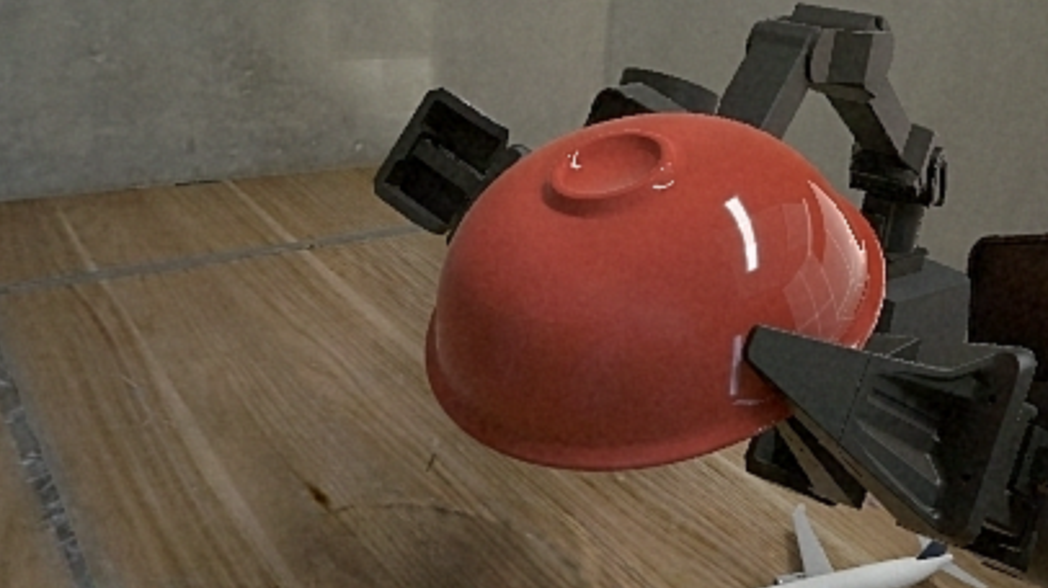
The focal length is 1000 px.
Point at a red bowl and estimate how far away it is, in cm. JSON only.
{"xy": [548, 333], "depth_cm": 29.5}
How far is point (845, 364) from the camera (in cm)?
28.8
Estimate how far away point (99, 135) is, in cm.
101.7
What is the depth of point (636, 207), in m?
0.311
